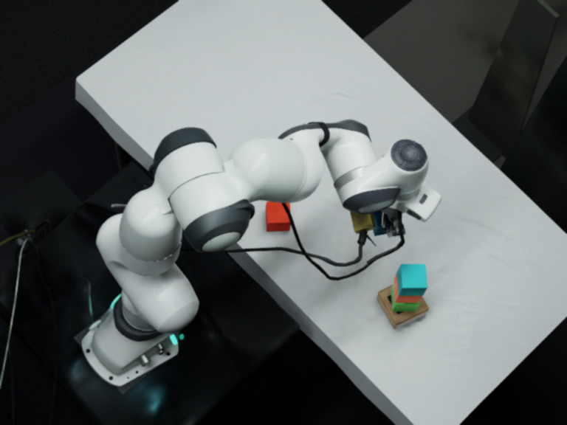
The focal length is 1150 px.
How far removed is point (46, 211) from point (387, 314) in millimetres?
903

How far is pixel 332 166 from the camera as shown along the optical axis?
7.182ft

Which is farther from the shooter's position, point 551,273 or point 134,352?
point 551,273

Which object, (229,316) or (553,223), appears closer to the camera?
(229,316)

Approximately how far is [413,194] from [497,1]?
178.0 centimetres

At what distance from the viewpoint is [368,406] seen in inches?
129.01

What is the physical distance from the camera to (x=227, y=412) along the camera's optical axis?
258.1cm

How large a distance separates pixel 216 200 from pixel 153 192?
129mm

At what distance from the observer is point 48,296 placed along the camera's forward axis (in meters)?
2.51

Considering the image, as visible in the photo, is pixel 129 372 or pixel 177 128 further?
pixel 177 128

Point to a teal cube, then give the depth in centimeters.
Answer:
(410,277), 242.8 centimeters

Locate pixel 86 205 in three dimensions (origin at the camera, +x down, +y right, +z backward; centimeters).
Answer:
(-1.6, -44.4, -259.2)

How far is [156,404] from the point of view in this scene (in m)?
2.43

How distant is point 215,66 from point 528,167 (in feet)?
3.43

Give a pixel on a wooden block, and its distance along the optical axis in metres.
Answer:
(394,316), 2.563 metres

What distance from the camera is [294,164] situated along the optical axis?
193.6cm

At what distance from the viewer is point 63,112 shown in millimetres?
3574

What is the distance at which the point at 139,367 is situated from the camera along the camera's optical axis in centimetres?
245.4

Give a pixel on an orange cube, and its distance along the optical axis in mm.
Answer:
(414,299), 2497 mm

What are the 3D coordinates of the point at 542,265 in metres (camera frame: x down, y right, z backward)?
(0.123, 0.603, -2.673)
